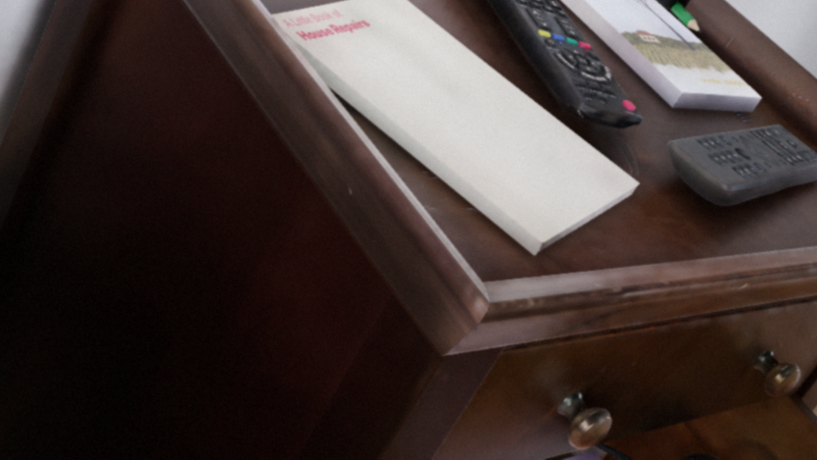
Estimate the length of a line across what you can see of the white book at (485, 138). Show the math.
Actual size ≈ 18.8 cm
Opposite edges: (316, 5), (588, 220)
Size in the image = sqrt((588 - 316)^2 + (220 - 5)^2) = 347 px
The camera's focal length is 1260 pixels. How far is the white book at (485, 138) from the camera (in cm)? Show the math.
Depth = focal length * actual size / size in the image = 1260 * 18.8 / 347 = 68.3 cm
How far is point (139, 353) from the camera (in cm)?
72.4
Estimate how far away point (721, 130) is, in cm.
84.6
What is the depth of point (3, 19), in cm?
85.2
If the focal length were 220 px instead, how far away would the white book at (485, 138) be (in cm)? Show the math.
Depth = focal length * actual size / size in the image = 220 * 18.8 / 347 = 11.9 cm
